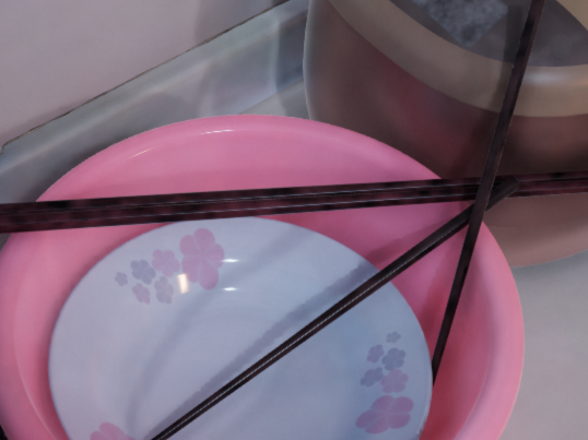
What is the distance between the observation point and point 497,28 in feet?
2.484

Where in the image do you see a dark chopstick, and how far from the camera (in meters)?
(481, 201), 0.751 meters

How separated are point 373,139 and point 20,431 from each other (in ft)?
0.858

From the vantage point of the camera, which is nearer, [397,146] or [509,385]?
[509,385]

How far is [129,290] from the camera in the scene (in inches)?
31.52

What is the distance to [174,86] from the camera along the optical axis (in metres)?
0.912

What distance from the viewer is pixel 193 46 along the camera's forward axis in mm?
927

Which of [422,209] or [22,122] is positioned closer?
[422,209]

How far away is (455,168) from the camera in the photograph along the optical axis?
0.807 metres

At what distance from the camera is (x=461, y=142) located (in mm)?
791

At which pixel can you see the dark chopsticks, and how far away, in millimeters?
(109, 214), 755 millimeters

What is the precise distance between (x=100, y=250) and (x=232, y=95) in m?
0.192

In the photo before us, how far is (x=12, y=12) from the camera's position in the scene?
801mm

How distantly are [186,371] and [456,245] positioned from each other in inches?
6.44

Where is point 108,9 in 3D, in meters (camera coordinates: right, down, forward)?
(-0.110, -0.125, 0.851)

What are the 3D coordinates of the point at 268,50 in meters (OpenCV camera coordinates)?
(-0.017, -0.112, 0.953)

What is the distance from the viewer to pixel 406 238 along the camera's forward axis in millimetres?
814

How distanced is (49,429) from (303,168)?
20.9cm
